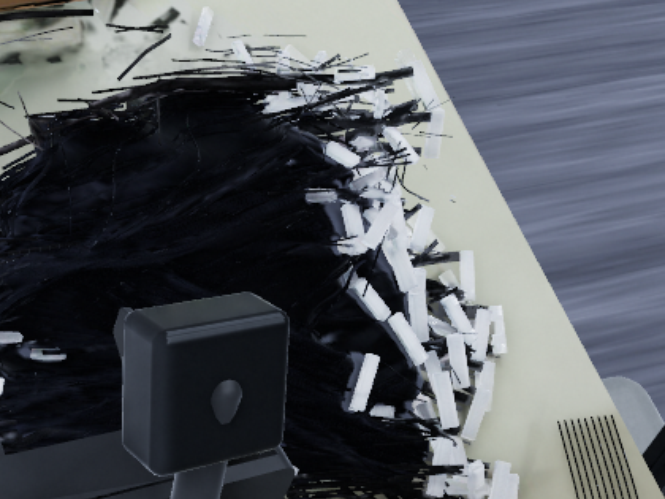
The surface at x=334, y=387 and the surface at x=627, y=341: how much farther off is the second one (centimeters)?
106.1 cm

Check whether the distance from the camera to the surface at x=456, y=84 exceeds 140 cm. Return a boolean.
true

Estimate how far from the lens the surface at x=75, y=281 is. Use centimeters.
64.7 cm

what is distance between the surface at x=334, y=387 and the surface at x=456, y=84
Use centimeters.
137.5 cm

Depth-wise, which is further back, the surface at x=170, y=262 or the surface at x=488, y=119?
the surface at x=488, y=119

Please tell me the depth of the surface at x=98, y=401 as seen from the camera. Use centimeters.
63.8 cm

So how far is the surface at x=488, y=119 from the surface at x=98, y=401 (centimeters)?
139.7 cm

